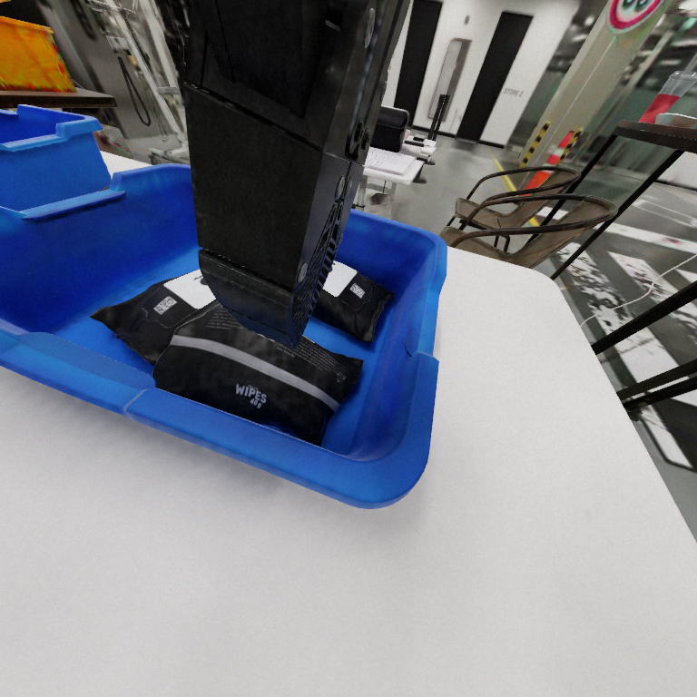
- the depth at the chair seen at (461, 206)?
- 156.6 cm
- hey which is further back, the table seen at (674, 139) or the black packet seen at (157, 321)
- the table
- Quick one: depth of the spot at (14, 322)?
- 15.7 cm
- How far off is the table seen at (674, 139) from the chair seen at (461, 206)?
- 92.2 cm
